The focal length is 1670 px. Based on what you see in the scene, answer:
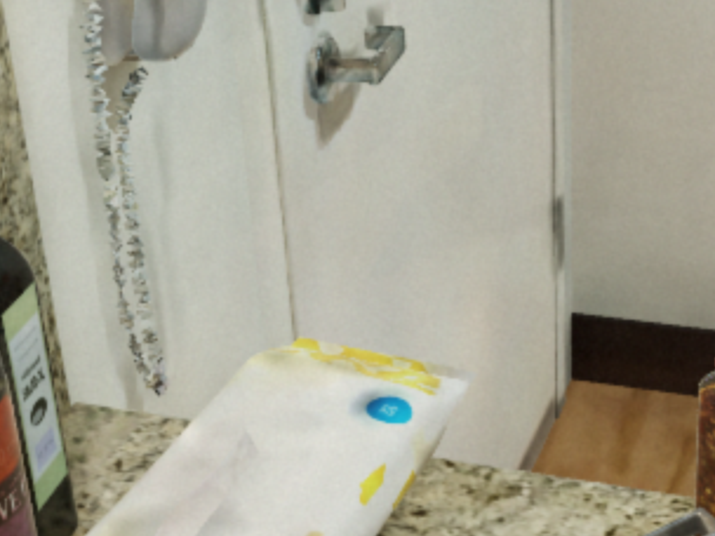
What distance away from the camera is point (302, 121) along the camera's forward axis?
1.496m

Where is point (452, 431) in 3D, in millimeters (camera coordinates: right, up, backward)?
(118, -202, -2071)

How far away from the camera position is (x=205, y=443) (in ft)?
3.240

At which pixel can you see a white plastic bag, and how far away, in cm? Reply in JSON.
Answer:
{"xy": [245, 499], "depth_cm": 93.4}

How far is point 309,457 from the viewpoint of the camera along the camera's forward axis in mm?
967

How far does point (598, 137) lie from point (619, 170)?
6.1 centimetres

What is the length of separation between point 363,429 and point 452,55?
38.30 inches

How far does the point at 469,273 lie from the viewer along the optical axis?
2062 mm

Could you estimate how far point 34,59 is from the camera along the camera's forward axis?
3.540 feet

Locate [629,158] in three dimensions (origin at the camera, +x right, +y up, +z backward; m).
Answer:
(0.411, 0.166, -2.523)

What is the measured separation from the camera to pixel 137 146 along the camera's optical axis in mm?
1225

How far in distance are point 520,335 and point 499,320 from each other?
0.417 ft

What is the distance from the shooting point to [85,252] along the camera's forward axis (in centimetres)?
117.1

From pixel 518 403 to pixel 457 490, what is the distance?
53.51 inches

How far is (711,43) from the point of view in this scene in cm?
239.2
